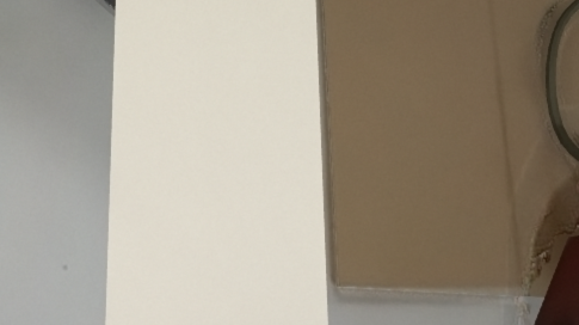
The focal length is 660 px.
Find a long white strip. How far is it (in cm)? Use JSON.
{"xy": [240, 112], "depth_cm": 5.2}
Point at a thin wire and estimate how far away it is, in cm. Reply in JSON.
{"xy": [552, 86], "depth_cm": 23.6}
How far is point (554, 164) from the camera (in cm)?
23.4
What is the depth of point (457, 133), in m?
0.24
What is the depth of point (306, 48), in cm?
5.3
